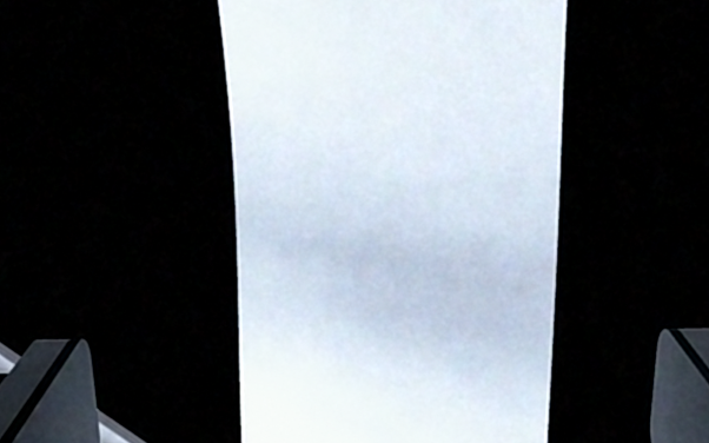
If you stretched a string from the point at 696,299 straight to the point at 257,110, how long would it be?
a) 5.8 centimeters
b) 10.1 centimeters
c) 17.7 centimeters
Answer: b
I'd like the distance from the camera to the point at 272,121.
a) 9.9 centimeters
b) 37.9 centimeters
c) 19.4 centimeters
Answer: c
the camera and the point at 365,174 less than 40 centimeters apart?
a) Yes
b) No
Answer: a
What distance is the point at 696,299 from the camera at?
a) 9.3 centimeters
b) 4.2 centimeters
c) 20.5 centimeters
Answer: c
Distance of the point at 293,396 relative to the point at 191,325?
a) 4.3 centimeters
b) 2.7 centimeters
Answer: b
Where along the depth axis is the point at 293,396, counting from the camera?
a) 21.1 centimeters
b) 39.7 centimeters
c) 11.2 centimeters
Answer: a
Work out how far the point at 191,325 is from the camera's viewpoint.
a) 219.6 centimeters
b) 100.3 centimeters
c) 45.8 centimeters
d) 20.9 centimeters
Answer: d
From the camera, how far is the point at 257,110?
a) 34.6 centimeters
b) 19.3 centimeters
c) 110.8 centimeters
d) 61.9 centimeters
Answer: b
